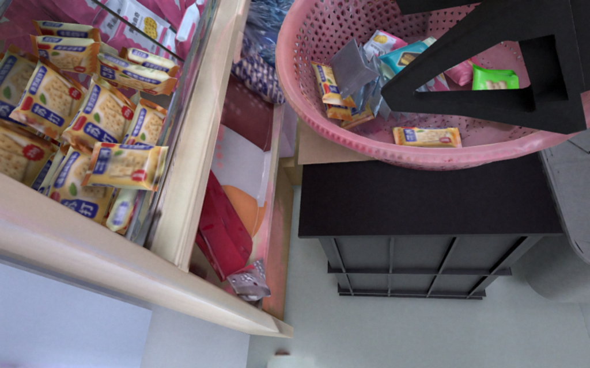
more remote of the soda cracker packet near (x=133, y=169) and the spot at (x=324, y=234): spot at (x=324, y=234)
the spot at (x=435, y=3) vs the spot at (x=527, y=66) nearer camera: spot at (x=527, y=66)
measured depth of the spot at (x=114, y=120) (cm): 34
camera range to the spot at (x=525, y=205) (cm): 41
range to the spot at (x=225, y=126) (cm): 63
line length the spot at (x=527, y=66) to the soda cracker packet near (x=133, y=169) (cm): 27
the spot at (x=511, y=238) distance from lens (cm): 43
